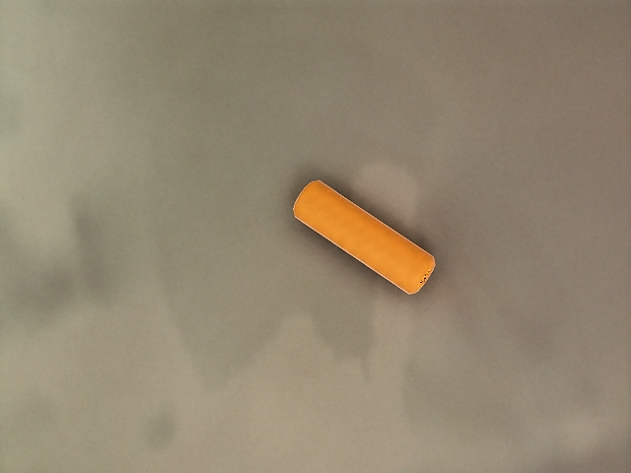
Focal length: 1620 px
The range from the camera to the small orange cylinder at column 392, row 251 is 46.1 centimeters.
The scene depth at point column 260, row 301 is 47.4 centimeters.
The small orange cylinder at column 392, row 251 and point column 179, row 470 sit about 8.7 centimeters from each other.
Point column 245, row 22 appears at a camera distance of 49.8 centimeters.
